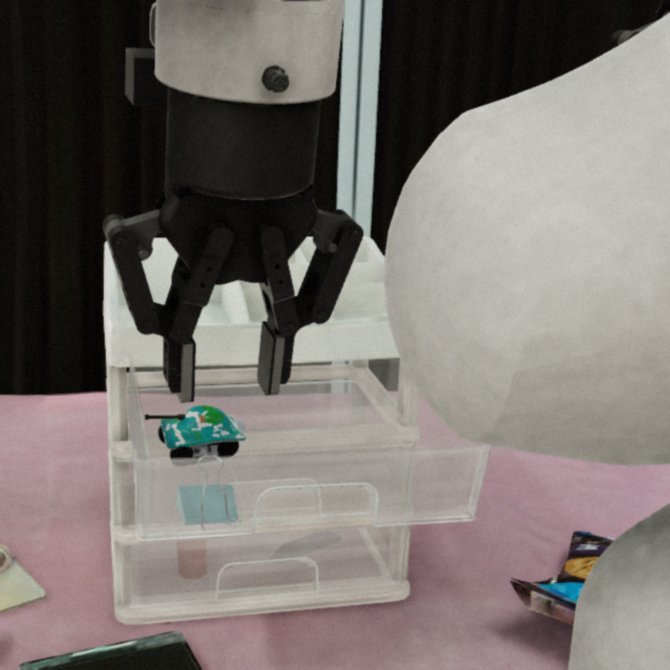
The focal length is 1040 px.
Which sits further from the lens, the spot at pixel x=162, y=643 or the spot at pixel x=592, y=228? the spot at pixel x=162, y=643
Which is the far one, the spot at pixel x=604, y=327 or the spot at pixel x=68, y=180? the spot at pixel x=68, y=180
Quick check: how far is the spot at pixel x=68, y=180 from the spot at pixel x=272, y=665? 87.4 centimeters
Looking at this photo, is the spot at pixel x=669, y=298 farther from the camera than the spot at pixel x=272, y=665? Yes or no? no
